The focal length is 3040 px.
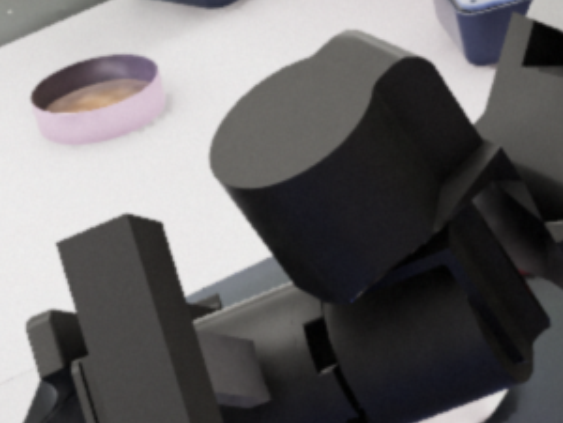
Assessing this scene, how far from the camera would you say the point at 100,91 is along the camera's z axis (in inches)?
55.74

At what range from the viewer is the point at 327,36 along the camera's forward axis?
1425 millimetres

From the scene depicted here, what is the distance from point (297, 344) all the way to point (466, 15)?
41.8 cm

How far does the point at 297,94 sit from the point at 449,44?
0.47 metres

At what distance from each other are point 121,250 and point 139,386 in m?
0.04

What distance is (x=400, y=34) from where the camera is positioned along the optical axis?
140.9cm

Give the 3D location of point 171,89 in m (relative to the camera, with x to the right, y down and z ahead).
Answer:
(-0.051, -0.057, 1.409)

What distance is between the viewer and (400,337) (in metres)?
0.94

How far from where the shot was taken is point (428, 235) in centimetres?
92.2

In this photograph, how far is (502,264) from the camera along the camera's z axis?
0.95 metres

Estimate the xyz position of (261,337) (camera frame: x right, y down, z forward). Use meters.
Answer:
(-0.006, 0.040, 0.961)

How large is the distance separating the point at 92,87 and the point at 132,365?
0.54 m

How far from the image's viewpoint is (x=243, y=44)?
1.44 metres

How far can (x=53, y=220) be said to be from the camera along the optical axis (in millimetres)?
1311

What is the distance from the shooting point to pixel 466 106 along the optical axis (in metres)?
1.32

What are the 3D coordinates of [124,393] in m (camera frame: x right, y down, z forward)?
(-0.046, 0.054, 0.899)
